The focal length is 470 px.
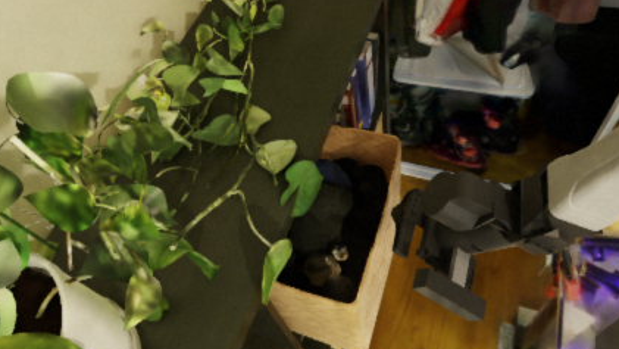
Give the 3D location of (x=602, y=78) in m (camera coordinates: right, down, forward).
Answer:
(1.276, -0.429, 2.160)

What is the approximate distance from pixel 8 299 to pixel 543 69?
2205 millimetres

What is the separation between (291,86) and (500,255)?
1624 mm

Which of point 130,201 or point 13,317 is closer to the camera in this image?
point 13,317

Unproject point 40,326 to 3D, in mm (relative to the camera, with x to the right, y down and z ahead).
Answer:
(-299, 166, 514)

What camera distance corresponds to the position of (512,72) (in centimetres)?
224.1

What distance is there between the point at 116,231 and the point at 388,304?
5.623 ft

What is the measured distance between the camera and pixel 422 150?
8.196 ft

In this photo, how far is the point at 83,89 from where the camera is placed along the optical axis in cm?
55.7

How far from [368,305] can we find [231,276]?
272 millimetres

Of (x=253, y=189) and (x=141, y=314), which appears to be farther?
(x=253, y=189)

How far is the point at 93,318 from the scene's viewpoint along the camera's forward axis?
0.546 meters

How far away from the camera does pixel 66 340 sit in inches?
18.24

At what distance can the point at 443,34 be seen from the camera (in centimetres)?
169.0

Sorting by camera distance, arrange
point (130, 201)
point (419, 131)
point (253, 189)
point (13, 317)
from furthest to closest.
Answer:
point (419, 131) → point (253, 189) → point (130, 201) → point (13, 317)

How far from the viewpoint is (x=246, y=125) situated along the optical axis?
804 millimetres

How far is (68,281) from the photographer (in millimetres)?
515

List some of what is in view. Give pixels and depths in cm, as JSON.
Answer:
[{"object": "white red jacket", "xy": [450, 6], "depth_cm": 158.6}]
